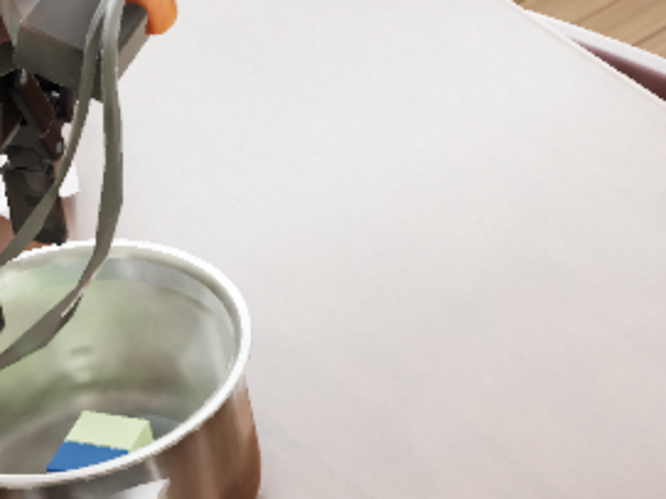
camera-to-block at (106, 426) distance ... 1.77 meters
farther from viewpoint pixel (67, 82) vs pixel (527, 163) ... pixel (527, 163)
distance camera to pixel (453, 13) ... 2.02 meters
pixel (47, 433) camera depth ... 1.82 meters
